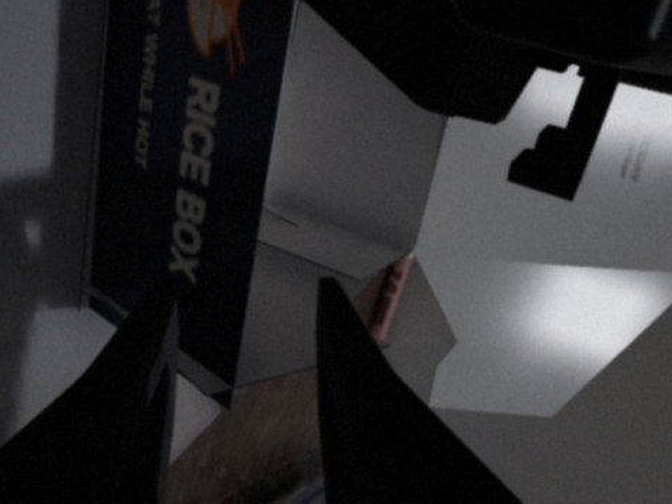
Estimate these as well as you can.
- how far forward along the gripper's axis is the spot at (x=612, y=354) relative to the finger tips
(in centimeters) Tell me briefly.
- Roughly 8.1 cm ahead of the tips.
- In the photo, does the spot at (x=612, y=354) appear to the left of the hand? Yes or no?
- No
